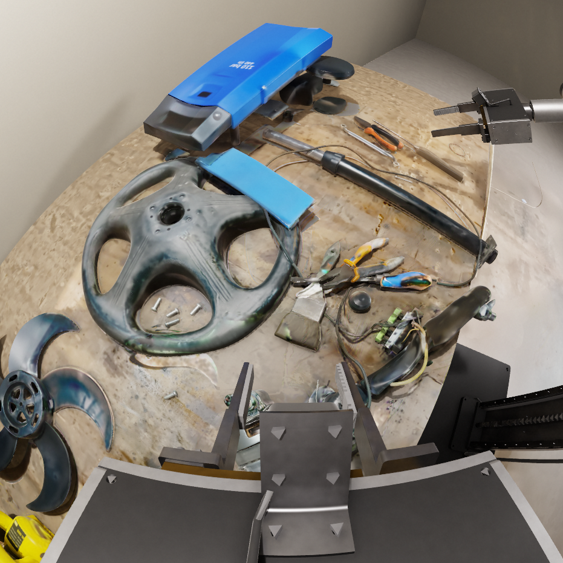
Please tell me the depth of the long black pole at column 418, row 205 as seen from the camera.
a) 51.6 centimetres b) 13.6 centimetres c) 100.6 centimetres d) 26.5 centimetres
a) 51.6 centimetres
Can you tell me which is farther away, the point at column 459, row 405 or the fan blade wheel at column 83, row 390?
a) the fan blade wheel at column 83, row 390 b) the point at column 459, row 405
b) the point at column 459, row 405
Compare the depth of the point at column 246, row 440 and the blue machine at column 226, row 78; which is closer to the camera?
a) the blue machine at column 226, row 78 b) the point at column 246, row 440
b) the point at column 246, row 440
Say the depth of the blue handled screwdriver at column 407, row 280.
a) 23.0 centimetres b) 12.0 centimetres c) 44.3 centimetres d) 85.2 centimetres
c) 44.3 centimetres
